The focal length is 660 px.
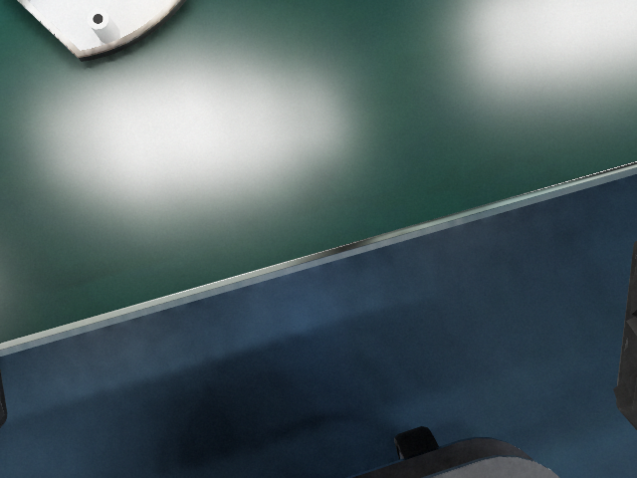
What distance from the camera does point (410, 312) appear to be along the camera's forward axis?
947 millimetres

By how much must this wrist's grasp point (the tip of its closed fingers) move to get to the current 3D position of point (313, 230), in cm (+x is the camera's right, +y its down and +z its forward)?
(0.0, -1.5, 8.1)

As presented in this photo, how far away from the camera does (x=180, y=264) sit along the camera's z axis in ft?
0.565

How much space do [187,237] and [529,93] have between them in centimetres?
10.0

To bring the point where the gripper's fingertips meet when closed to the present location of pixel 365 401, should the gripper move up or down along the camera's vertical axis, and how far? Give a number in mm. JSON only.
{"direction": "down", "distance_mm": 219}

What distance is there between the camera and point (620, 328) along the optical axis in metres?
0.945

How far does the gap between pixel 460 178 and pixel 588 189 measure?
2.861ft

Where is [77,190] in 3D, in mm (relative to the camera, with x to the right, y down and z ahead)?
(-64, -13, 174)

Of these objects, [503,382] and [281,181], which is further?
[503,382]

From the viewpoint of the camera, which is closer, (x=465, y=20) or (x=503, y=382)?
(x=465, y=20)

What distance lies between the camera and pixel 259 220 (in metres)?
0.173

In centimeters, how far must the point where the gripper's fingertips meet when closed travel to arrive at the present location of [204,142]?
9.7

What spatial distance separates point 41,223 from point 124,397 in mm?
818

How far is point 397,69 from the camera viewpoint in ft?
0.584

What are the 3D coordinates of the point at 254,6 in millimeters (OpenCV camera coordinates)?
(-18, -64, 180)

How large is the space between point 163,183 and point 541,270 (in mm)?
863

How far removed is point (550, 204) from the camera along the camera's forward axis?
96.4 cm

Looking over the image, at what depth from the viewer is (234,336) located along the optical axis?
94.2cm

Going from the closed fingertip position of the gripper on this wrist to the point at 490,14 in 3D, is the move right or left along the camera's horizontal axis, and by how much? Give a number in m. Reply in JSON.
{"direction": "right", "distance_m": 0.048}

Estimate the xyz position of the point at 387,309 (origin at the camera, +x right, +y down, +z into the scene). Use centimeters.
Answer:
(10.0, 10.1, 94.7)

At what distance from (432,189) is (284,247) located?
4.2cm

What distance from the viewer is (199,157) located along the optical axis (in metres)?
0.175

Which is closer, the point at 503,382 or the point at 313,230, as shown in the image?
the point at 313,230

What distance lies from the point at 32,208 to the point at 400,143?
0.099m

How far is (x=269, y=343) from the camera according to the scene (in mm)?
941
